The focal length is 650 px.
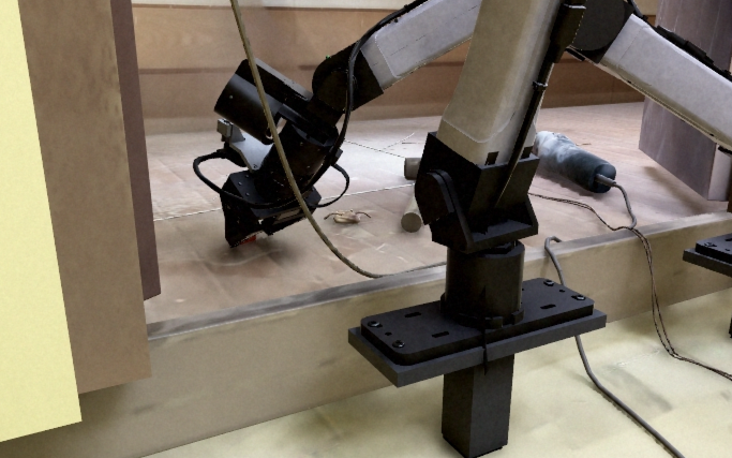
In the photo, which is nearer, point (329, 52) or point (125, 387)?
point (125, 387)

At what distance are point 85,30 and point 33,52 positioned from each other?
0.032 meters

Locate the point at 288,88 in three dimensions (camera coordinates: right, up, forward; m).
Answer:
(-0.079, 0.145, 0.669)

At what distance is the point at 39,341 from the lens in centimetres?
42.9

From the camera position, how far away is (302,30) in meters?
1.720

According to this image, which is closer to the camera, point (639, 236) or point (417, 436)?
point (417, 436)

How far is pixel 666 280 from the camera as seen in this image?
843 mm

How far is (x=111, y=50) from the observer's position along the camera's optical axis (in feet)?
1.329

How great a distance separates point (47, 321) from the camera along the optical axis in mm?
428

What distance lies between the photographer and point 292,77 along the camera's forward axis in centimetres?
174.1

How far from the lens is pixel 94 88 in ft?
1.333

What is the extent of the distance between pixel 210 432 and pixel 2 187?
292 mm

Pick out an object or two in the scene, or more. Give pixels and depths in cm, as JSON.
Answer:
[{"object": "grey cord", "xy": [584, 360], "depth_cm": 67.8}]

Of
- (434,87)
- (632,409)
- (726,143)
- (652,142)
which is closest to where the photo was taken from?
(632,409)

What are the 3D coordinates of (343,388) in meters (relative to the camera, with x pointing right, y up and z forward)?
(-0.022, -0.158, 0.640)

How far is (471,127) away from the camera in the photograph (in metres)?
0.470

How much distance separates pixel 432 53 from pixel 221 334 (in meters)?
0.345

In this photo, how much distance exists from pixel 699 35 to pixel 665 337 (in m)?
0.492
